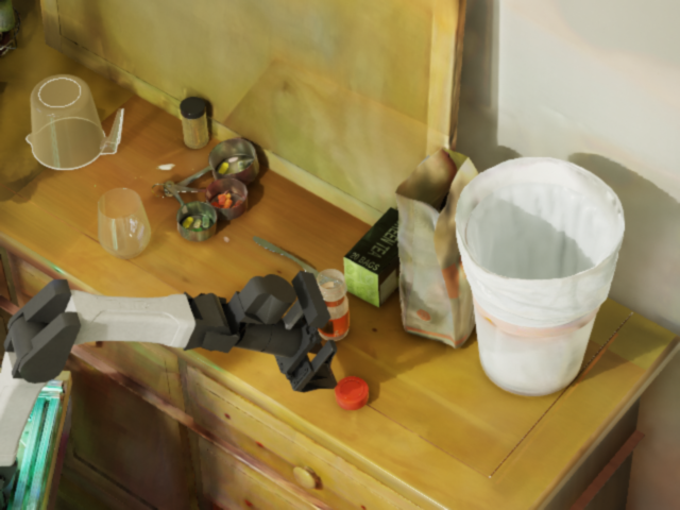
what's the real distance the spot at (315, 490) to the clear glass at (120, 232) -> 1.7 ft.
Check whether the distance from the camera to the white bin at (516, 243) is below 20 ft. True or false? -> True.
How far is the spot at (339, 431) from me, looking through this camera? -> 10.2 ft.
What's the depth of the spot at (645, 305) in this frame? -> 10.7 ft.
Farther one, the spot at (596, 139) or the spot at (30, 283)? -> The spot at (30, 283).
